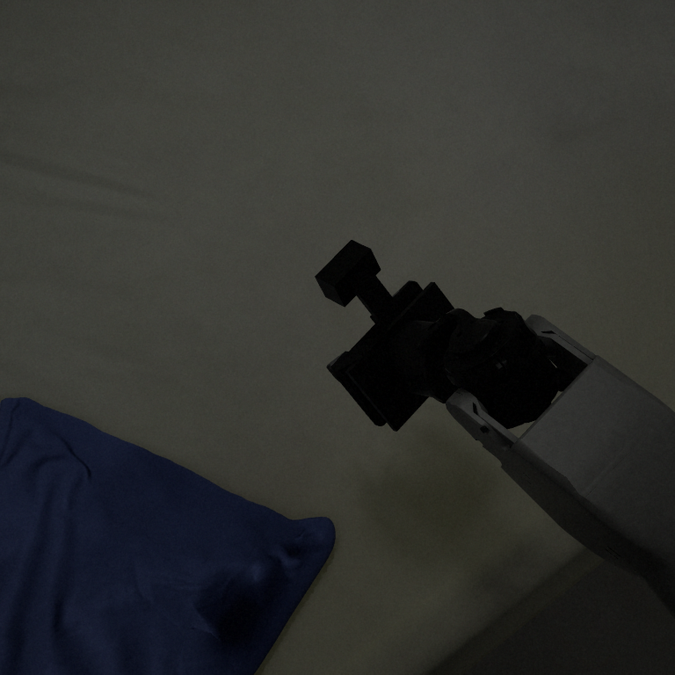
Prompt: What depth does the camera see the spot at x=365, y=361 at? Give it in millimeters. Tell me briefly.
Response: Depth: 1027 mm.

Prompt: The spot at x=520, y=465 and the spot at x=90, y=642: which one is nearer to the camera? Tell me briefly.
Response: The spot at x=520, y=465 is nearer.

Prompt: Would you say the spot at x=638, y=526 is behind the spot at x=21, y=655, depth-wise, from the camera's view? (Y/N)
Response: N

Prompt: Find the depth of the spot at x=248, y=590. Give it in millimeters. Tell me briefly.
Response: Approximately 1178 mm.

Prompt: Need depth of the spot at x=170, y=509 from the camera. Give it in millimeters. Tell me briefly.
Response: I'd estimate 1208 mm.

Prompt: What is the direct line distance between the spot at x=21, y=655 and the spot at x=365, y=361? Give it in millimeters. Tell me briefly.
Response: ~414 mm

Prompt: Give the 3D distance separating the spot at x=638, y=526 and the spot at x=520, y=465. Give it in millimeters. Tell me briefly.
Response: Straight line: 90 mm.

